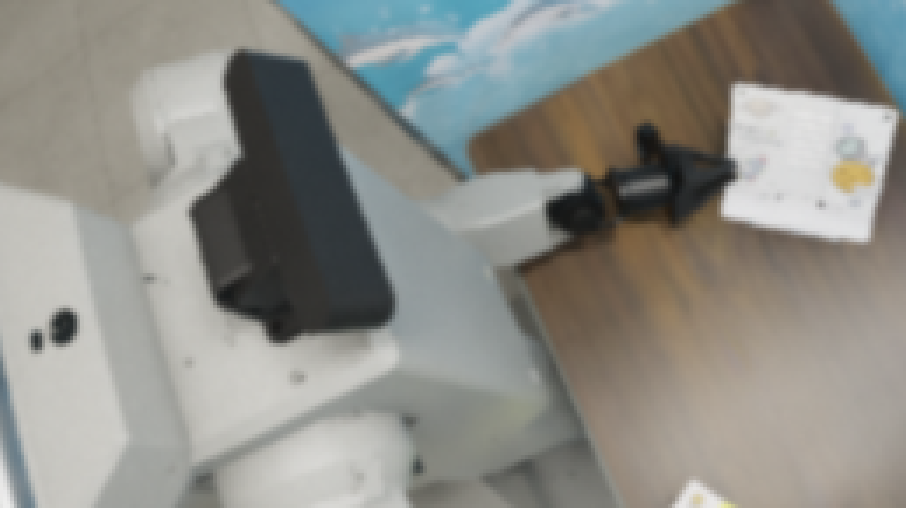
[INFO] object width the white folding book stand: 0.210 m.
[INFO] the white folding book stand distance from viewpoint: 1.138 m.
